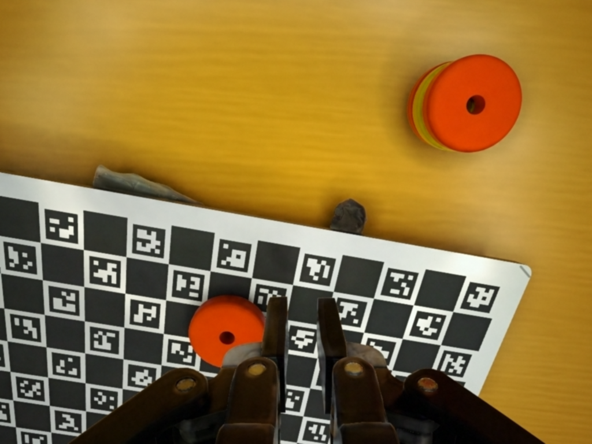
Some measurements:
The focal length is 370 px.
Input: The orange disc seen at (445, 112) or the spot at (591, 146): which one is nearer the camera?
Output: The orange disc seen at (445, 112)
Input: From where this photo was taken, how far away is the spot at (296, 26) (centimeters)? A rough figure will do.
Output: Approximately 17 centimeters
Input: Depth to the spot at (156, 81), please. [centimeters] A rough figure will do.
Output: Approximately 17 centimeters
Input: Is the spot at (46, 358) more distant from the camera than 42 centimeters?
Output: No
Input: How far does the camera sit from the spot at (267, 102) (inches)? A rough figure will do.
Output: Approximately 7 inches
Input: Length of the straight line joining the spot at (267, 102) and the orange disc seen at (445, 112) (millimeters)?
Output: Approximately 79 millimeters
